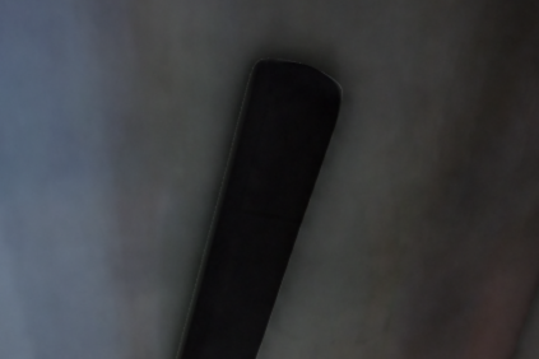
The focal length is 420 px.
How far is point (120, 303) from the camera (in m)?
0.235
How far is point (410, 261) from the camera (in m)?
0.294
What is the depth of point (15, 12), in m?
0.167
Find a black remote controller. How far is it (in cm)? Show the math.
Location: (278, 192)
Opposite edges: (210, 226), (294, 248)
Apparent size = sqrt((294 - 210)**2 + (248 - 226)**2) = 87 px
Actual size ~ 4.6 cm
Distance from the camera = focal length * actual size / apparent size = 420 * 4.6 / 87 = 22.2 cm
